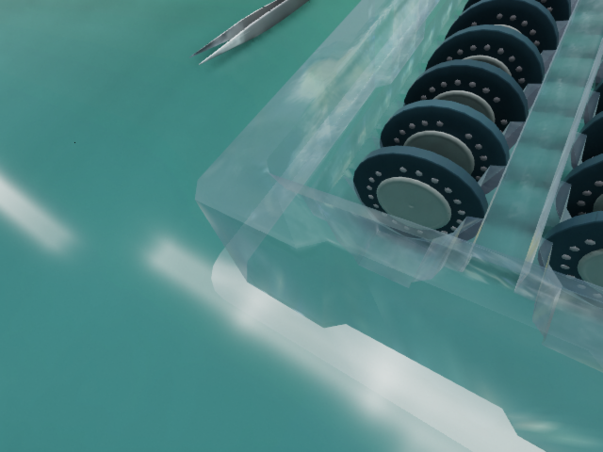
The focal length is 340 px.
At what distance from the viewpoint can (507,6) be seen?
11.7 cm

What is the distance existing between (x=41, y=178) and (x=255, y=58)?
0.146m

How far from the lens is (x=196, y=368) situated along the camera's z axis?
111 millimetres

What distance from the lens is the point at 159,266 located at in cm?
13.8

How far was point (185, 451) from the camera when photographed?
0.321 ft

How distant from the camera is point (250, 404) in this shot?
10.1 centimetres

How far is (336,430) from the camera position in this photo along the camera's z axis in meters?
0.092

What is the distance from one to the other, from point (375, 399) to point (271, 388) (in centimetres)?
3.1

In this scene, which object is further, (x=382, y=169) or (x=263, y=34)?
(x=263, y=34)

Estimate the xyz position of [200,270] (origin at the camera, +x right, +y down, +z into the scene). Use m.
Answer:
(-0.040, 0.018, 0.133)

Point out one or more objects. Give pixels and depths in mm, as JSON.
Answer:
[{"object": "silver metal tweezers", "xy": [252, 24], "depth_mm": 224}]

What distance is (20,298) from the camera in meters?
0.145

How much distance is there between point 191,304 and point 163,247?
0.033m

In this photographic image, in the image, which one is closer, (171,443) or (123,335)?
(171,443)

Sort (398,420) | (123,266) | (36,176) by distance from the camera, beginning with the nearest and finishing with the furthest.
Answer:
1. (398,420)
2. (123,266)
3. (36,176)

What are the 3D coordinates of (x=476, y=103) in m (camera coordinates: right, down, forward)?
(0.056, -0.039, 0.107)

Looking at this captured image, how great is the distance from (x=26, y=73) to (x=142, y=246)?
0.259 meters

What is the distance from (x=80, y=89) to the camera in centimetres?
24.7
